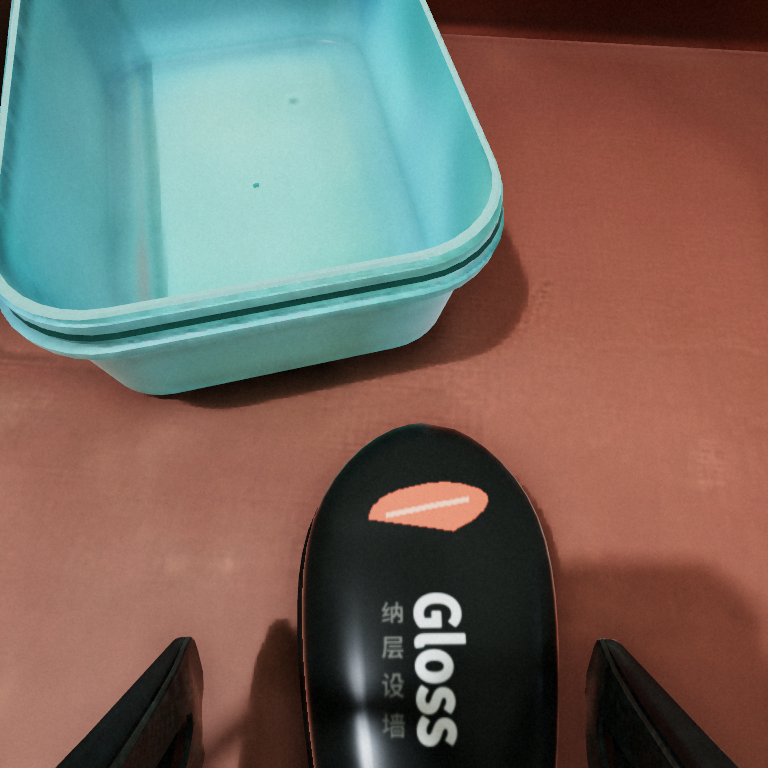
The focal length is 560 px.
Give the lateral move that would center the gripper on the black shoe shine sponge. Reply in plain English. Compared with the fingertips, the black shoe shine sponge sits off to the side by 0.001 meters to the left.
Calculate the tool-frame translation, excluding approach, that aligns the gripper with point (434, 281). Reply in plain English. Lining the jaws up with point (434, 281) requires a translation of 0.010 meters to the right and 0.056 meters up.
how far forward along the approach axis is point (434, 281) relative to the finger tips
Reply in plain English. Along where the gripper points, the separation between its tips and point (434, 281) is 0.055 meters.
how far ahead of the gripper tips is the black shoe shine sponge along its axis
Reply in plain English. For the fingertips to be even with the black shoe shine sponge, the arm must advance 0.007 meters.
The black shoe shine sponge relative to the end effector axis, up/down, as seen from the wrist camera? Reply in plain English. In the wrist view, the vertical jog that puts the tool tip in line with the black shoe shine sponge is 0.009 meters up.
